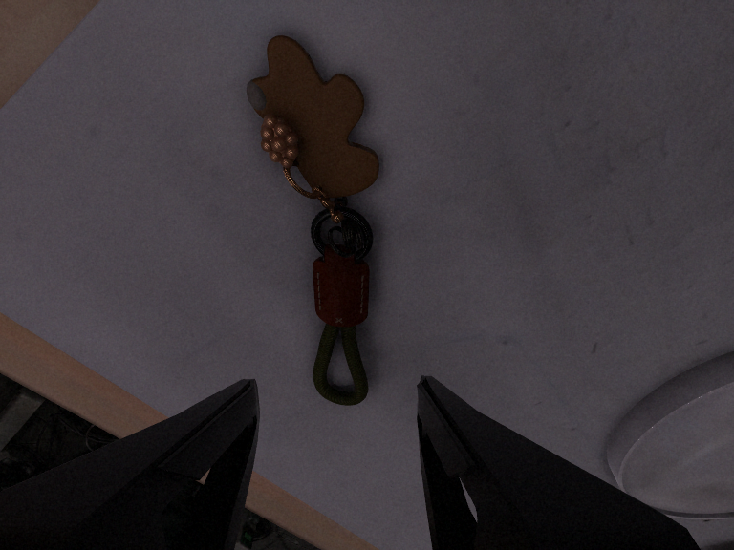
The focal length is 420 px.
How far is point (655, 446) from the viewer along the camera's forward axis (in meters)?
0.253

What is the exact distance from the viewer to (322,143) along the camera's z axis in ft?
0.501

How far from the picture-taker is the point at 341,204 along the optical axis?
0.169 metres

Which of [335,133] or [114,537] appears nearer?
[114,537]

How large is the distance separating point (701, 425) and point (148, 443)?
0.287 m

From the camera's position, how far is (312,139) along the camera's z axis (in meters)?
0.152

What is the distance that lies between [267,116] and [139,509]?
119 millimetres

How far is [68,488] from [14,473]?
1882mm

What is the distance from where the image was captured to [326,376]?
22.8cm

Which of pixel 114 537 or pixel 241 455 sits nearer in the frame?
pixel 114 537

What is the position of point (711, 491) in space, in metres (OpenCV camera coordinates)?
(0.232, 0.146, 0.285)

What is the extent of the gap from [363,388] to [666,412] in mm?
166

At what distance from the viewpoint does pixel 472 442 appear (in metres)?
0.078

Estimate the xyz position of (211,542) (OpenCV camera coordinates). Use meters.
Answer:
(-0.036, 0.063, 0.099)

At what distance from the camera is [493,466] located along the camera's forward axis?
6.9 cm

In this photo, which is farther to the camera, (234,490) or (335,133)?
(335,133)

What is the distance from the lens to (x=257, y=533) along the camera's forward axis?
175.2 centimetres

